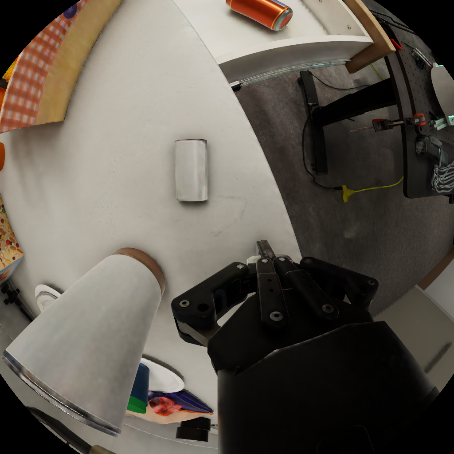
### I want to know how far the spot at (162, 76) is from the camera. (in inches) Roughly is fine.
Around 5 in.

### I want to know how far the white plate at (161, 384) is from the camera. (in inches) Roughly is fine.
Around 11 in.

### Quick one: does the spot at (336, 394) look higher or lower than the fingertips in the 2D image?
The spot at (336, 394) is lower in the 2D image.

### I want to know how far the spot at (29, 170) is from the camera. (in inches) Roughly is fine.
Around 6 in.

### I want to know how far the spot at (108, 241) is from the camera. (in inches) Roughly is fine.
Around 7 in.

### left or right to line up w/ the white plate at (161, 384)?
I'd say left.

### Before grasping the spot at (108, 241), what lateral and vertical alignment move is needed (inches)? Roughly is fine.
7 in left and 0 in up in the tool frame.

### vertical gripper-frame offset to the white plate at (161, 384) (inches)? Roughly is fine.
Jog 14 in down.

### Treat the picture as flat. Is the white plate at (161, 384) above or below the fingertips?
In the picture, the white plate at (161, 384) is below the fingertips.

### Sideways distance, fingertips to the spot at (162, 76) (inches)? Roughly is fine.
It's 4 in left.

